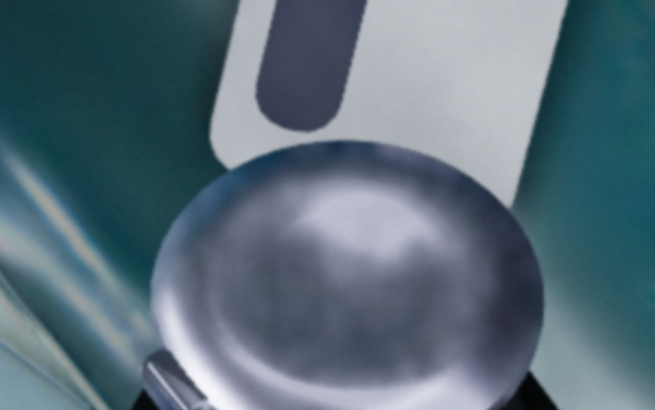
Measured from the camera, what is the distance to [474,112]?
275 mm

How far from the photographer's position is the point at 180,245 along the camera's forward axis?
0.395 ft

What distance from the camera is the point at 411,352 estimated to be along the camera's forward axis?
4.36 inches

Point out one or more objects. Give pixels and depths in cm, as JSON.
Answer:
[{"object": "silver cap", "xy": [269, 312], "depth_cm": 11.5}]

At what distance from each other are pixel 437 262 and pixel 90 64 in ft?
0.635

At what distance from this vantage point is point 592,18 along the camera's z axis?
279 mm

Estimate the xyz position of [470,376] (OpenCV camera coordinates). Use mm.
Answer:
(14, 17, 109)

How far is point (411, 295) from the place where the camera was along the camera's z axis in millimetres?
117

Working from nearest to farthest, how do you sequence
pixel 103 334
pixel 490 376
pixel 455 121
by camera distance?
pixel 490 376 < pixel 455 121 < pixel 103 334

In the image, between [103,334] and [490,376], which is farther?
[103,334]

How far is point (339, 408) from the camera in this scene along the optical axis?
10.7 centimetres

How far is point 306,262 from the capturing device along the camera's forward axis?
0.120 meters

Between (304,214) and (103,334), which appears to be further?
(103,334)

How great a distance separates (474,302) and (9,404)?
0.179 meters

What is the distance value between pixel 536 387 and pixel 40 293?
0.655 feet

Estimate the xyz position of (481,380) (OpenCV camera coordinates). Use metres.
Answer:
(0.015, 0.018, 0.109)

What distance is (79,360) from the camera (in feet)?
0.976

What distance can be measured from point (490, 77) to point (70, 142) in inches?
4.43
